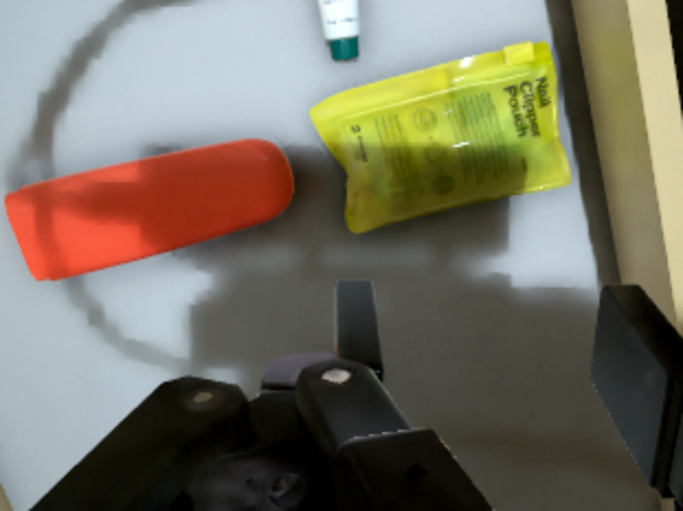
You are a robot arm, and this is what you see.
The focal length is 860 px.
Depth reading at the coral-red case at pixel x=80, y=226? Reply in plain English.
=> Roughly 359 millimetres from the viewpoint.
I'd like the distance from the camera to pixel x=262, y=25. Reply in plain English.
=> The camera is 348 millimetres from pixel x=262, y=25.
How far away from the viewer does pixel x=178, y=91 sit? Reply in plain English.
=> Depth: 358 millimetres.
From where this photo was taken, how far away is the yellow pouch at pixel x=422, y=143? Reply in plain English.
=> Roughly 341 millimetres from the viewpoint.
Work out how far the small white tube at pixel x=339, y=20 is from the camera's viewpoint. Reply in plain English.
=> Roughly 332 millimetres.
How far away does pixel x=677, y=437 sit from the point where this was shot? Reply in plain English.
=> I'd estimate 132 millimetres.
